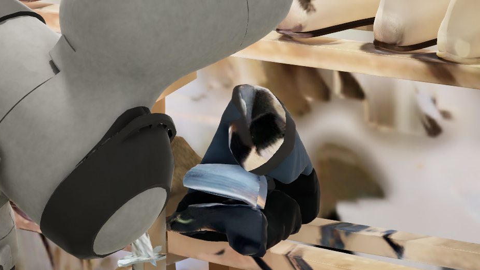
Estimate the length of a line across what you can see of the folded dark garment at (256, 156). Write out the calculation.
Physical span ≈ 11.7 cm
Opposite edges: (233, 199), (285, 106)
Span in pixels = √((285 - 233)² + (199 - 106)²) = 107 px
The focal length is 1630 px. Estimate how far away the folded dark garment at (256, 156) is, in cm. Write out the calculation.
Depth = focal length × physical span / span in pixels = 1630 × 11.7 / 107 = 178.2 cm
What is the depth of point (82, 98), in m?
1.138
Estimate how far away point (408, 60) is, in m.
1.636
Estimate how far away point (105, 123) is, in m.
1.130
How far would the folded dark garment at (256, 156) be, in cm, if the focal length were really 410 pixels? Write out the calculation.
Depth = focal length × physical span / span in pixels = 410 × 11.7 / 107 = 44.8 cm
